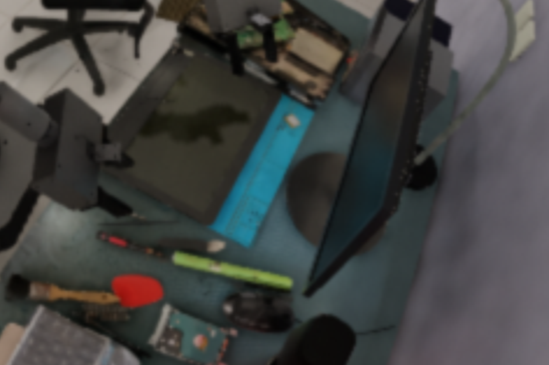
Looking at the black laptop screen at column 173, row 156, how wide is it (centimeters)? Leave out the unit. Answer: 18.1
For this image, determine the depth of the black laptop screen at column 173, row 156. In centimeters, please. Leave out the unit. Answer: 93.5
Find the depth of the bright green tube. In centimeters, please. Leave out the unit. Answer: 87.3
